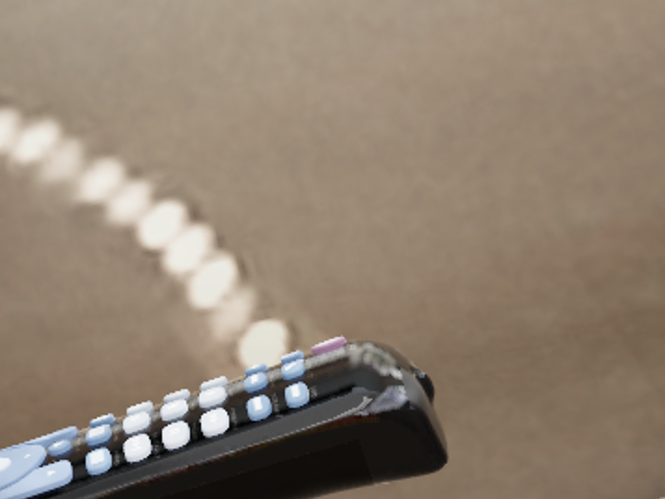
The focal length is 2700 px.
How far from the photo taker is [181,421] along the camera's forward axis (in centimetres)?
62.3

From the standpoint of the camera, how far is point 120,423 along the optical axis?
64.0 cm

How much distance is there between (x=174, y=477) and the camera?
61.3 centimetres

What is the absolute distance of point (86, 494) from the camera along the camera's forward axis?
2.014 feet

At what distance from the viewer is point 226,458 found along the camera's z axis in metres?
0.61

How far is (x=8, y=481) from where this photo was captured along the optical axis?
624 millimetres

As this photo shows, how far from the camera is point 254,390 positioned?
0.63 m

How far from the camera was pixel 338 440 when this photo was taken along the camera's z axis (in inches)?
24.11
